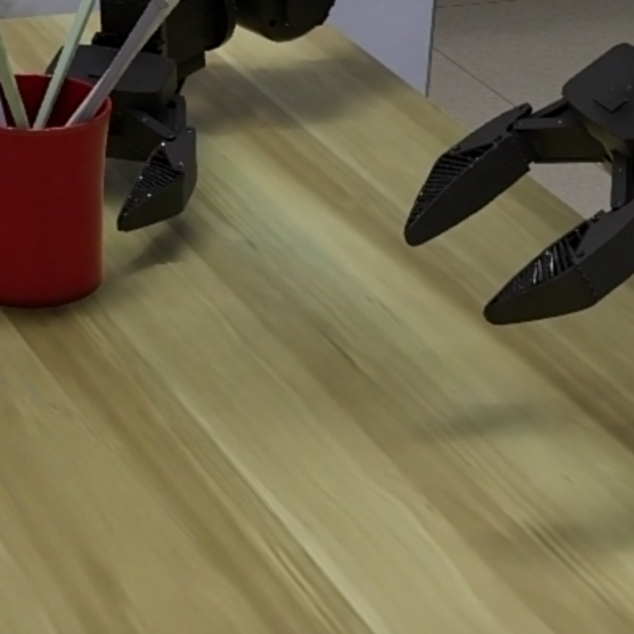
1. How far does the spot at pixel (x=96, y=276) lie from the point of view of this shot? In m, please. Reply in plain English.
1.48m from the camera.
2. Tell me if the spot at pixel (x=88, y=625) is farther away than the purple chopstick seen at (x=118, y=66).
Nope.
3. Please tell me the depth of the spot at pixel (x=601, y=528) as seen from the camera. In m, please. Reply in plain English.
Estimated at 1.27m.
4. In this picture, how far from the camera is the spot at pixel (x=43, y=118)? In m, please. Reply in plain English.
1.48m or so.
